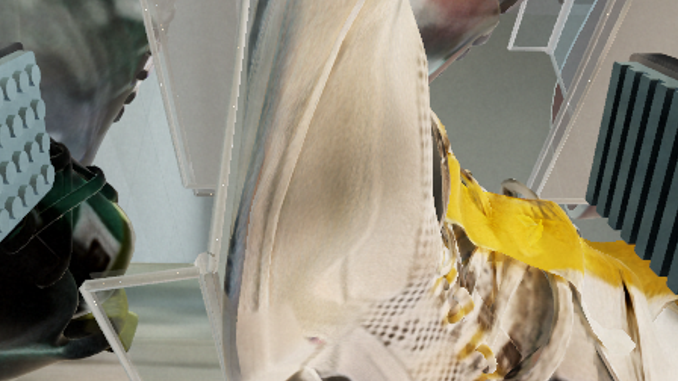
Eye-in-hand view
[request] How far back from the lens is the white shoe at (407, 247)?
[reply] ~13.6 centimeters
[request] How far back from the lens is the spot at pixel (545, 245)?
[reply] ~19.1 centimeters
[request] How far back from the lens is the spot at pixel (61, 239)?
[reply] ~22.2 centimeters
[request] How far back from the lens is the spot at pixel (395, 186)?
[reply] ~12.4 centimeters
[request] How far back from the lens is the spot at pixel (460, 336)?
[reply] ~17.0 centimeters
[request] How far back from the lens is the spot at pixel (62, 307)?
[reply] ~22.1 centimeters
